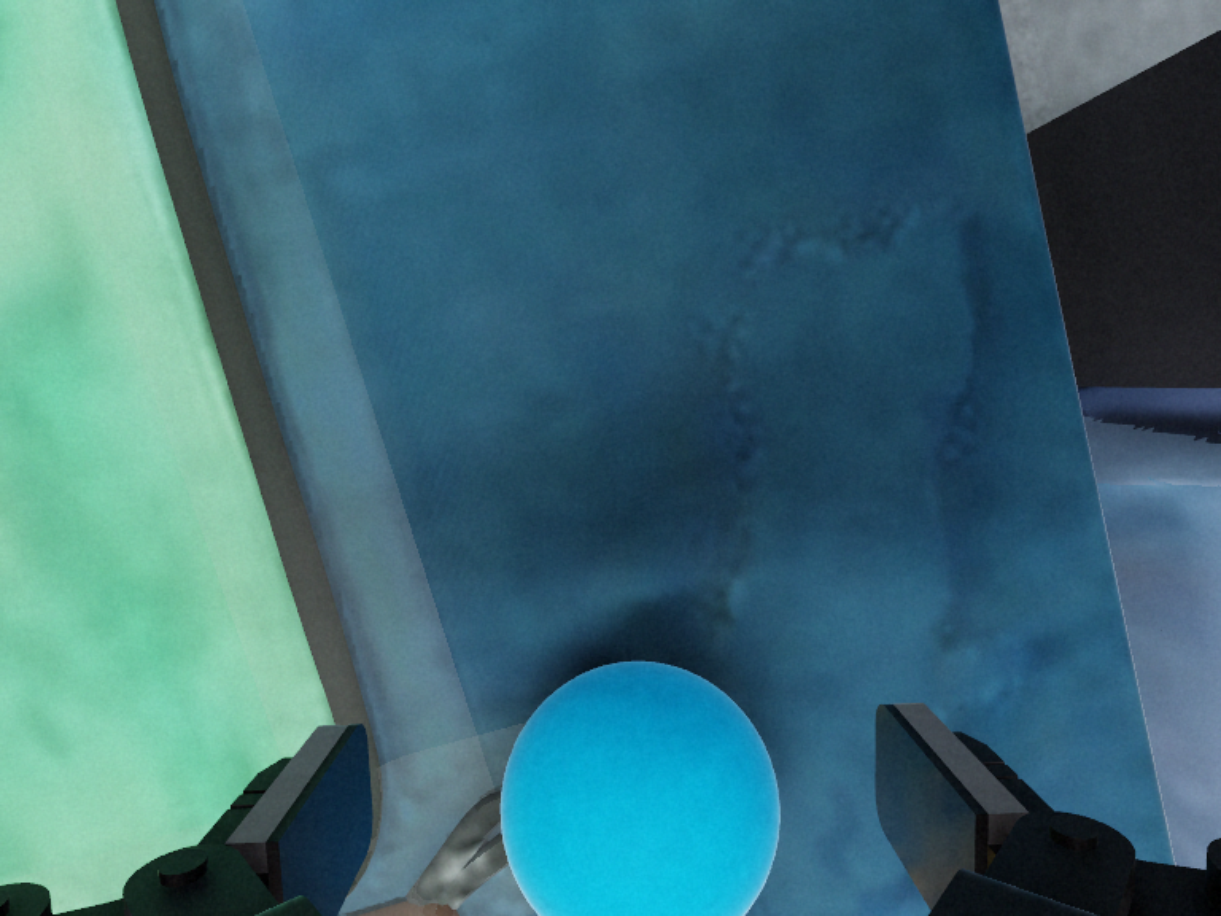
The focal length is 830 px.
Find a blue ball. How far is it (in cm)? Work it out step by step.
Pixel: (649, 741)
Edge pixels: (502, 788), (777, 788)
Span in pixels = 777 - 502 = 275 px
True span: about 5.8 cm
Depth = focal length * true span / span in pixels = 830 * 5.8 / 275 = 17.5 cm
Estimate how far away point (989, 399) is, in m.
0.213
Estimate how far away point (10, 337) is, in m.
0.195
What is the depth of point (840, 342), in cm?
20.9
